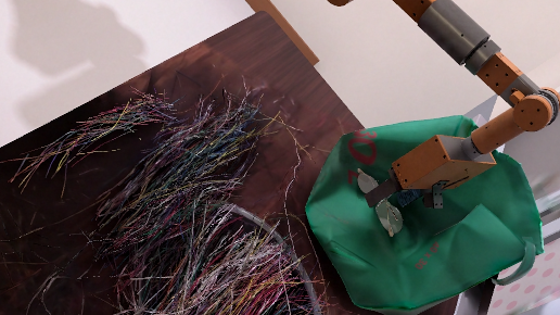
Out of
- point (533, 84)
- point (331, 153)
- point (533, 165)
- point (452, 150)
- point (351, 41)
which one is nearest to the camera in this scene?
point (533, 84)

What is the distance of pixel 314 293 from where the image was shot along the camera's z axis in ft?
3.125

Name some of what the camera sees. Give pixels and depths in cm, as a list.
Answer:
- eyeglasses [387, 221]: 105.7 cm

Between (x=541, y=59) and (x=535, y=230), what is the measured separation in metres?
1.541

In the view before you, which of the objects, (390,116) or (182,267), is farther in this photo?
(390,116)

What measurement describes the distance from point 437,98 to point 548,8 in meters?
0.550

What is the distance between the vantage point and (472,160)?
0.922 metres

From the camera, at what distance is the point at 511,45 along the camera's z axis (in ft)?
7.702

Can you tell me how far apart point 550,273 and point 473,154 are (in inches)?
16.82

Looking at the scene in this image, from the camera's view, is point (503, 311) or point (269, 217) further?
point (503, 311)

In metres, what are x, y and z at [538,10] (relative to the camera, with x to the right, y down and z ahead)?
(0.958, -0.544, 2.254)

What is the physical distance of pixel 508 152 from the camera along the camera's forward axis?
1895 mm

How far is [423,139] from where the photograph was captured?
1006 millimetres

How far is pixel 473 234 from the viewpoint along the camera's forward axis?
0.982 m

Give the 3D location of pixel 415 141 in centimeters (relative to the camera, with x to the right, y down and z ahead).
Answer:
(22.4, -2.6, 101.3)

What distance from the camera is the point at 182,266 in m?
0.797

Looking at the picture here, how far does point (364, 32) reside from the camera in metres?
2.575

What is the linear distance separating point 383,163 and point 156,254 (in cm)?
46.2
